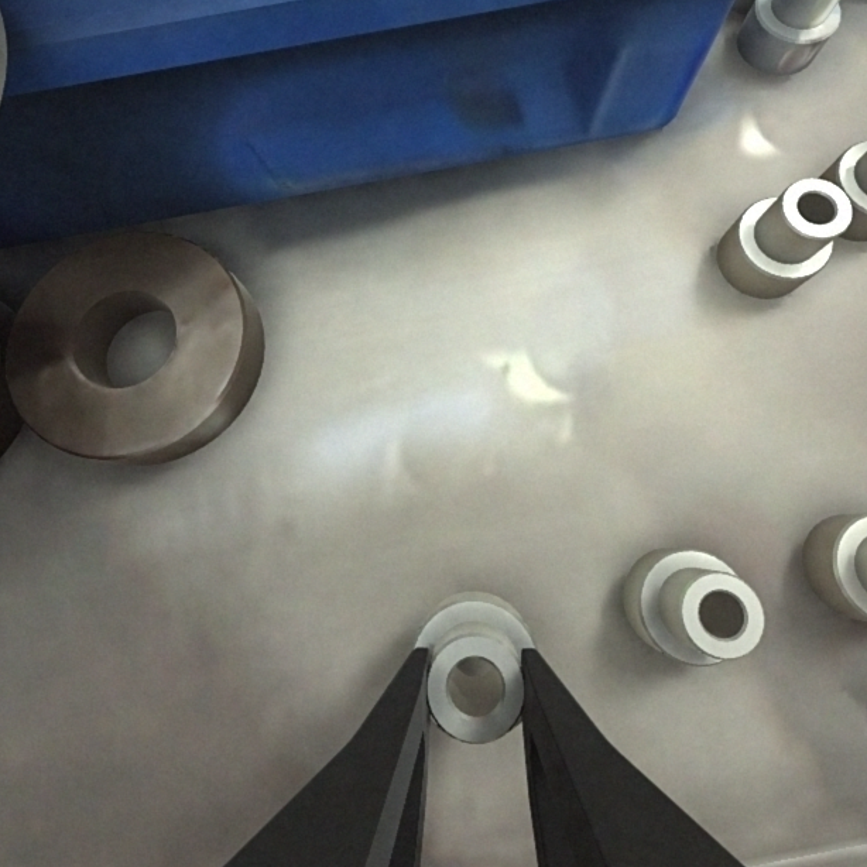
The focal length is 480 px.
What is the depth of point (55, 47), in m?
0.10
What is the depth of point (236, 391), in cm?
14.5
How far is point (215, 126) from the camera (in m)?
0.14
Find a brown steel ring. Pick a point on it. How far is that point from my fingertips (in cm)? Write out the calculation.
Where the fingertips would meet: at (475, 673), depth: about 10.1 cm
Brown steel ring: at (72, 353), depth: about 14.3 cm
Ahead = object depth - fingertip depth = 14.3 - 10.1 = 4.2 cm
Right of the fingertips: about -11.9 cm
Down from the fingertips: about -7.4 cm
Straight-line distance = sqrt(ahead^2 + right^2 + down^2) = sqrt(4.2^2 + (-11.9)^2 + (-7.4)^2) = 14.6 cm
